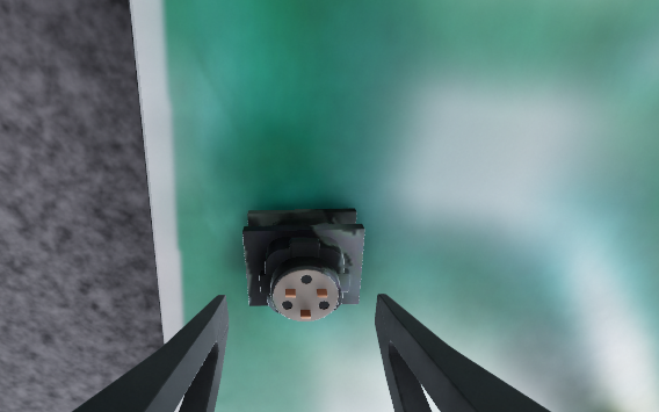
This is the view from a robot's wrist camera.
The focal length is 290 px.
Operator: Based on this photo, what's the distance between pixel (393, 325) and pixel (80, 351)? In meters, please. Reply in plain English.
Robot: A straight line from pixel (393, 325) to pixel (80, 351) would be 1.630m long.
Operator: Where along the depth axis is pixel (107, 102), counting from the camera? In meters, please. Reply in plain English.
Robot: The camera depth at pixel (107, 102) is 0.734m.
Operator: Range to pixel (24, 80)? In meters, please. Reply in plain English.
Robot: The estimated depth of pixel (24, 80) from the camera is 0.670m.
